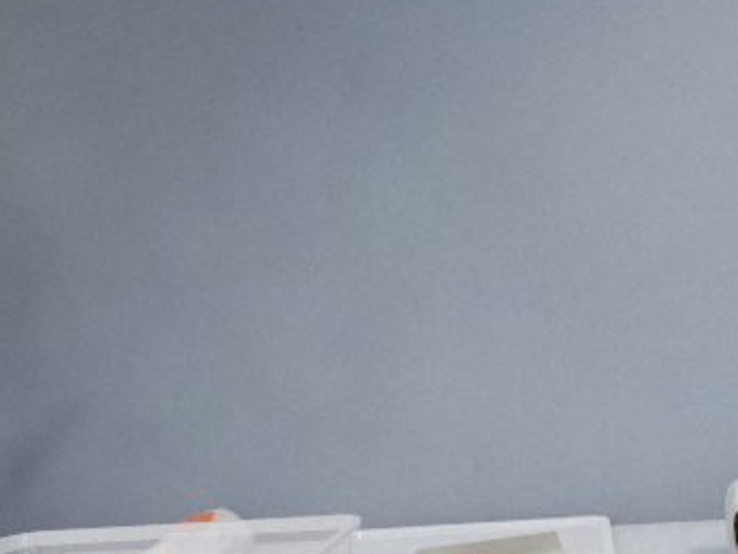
- Taking 100 inches as the threshold, is point (167, 463) beyond it from the camera?
a) No
b) Yes
- a
- Work out how far point (122, 18) is from the camera's viewpoint.
a) 48.6 inches
b) 24.8 inches
- a
- What depth would a depth sensor at the camera report for point (338, 86)?
a) 44.8 inches
b) 27.7 inches
- a
- Please report the distance between the lens and point (598, 24).
a) 41.3 inches
b) 9.6 inches
c) 19.9 inches
d) 4.7 inches
- a
- Camera distance of point (378, 467)?
a) 42.9 inches
b) 85.2 inches
- a
- distance from point (598, 24) to point (122, 18)?
a) 39.0 inches
b) 25.4 inches
- b
- Determine whether point (139, 403) is positioned at a distance of less than 30 inches from the camera.
a) No
b) Yes
- a
